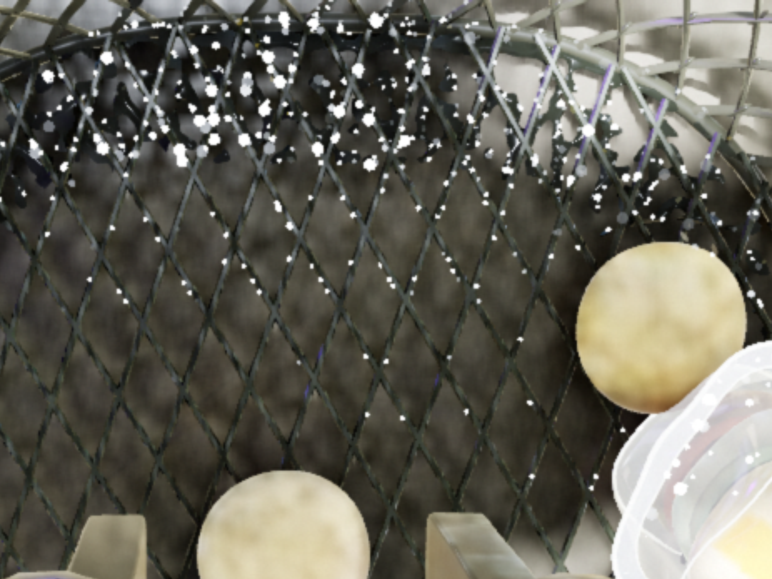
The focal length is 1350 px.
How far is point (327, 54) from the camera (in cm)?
18.7
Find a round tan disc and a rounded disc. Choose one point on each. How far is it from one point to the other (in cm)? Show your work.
Round tan disc: at (317, 548), depth ≈ 18.3 cm
Rounded disc: at (671, 339), depth ≈ 18.0 cm
Offset in the image plane ≈ 5.5 cm
Depth offset = 18.3 - 18.0 = 0.3 cm
Straight-line distance = √(offset in the image plane² + depth offset²) = √(5.5² + 0.3²) = 5.5 cm
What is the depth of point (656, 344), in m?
0.179
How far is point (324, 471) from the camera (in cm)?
19.5
